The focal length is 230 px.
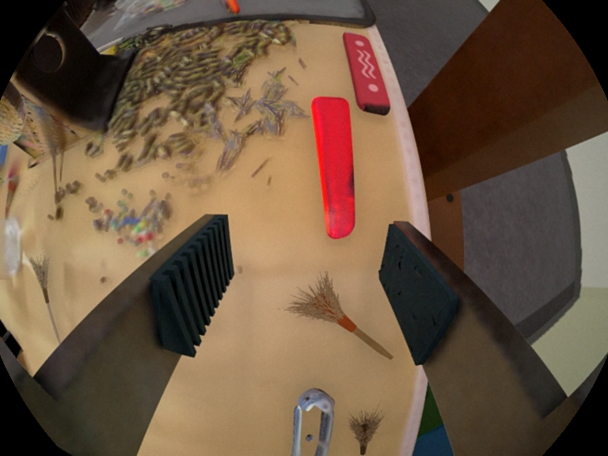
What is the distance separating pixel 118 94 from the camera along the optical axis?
112 mm

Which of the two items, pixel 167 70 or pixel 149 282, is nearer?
pixel 149 282

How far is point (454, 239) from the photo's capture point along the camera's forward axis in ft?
1.954

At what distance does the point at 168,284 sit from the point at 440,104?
34.4cm

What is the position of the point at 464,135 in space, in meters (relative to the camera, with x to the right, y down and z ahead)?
(0.189, -0.109, 0.206)

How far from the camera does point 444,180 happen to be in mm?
318

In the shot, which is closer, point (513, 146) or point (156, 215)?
point (156, 215)

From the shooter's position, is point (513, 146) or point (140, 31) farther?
point (513, 146)

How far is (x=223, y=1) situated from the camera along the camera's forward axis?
0.381 ft

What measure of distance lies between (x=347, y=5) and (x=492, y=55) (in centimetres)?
15.8

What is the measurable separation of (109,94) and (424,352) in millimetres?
231

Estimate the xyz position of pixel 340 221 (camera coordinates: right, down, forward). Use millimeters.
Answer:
(17, -3, 108)

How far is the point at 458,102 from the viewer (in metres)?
0.203

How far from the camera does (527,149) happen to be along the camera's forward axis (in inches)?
6.45

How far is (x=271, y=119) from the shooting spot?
12.2 cm

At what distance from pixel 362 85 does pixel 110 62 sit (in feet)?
0.678

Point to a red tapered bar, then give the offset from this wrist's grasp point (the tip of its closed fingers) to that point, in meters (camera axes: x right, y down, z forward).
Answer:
[336, 139], offset (0.016, -0.054, 0.035)

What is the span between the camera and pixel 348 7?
0.138 m

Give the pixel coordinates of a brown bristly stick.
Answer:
(364, 439)
